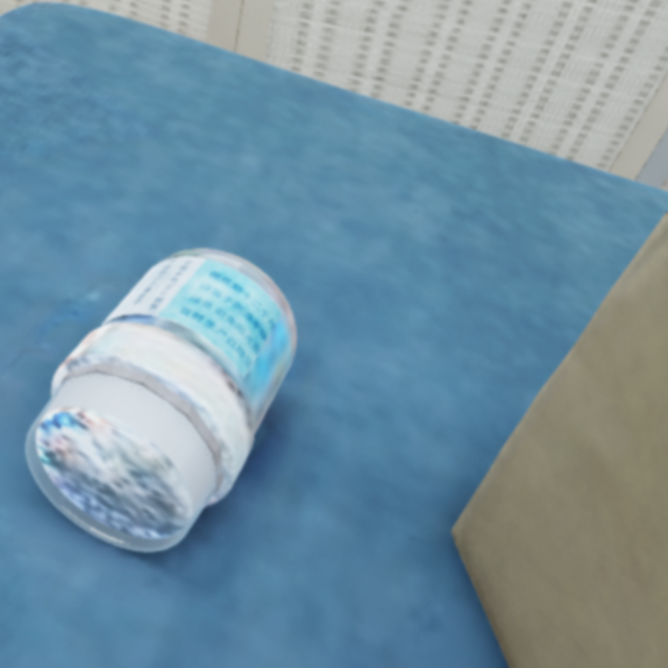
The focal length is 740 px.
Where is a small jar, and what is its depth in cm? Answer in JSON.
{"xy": [189, 289], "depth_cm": 25.1}
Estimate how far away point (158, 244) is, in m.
0.370
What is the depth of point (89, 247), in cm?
35.8
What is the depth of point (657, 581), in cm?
18.2
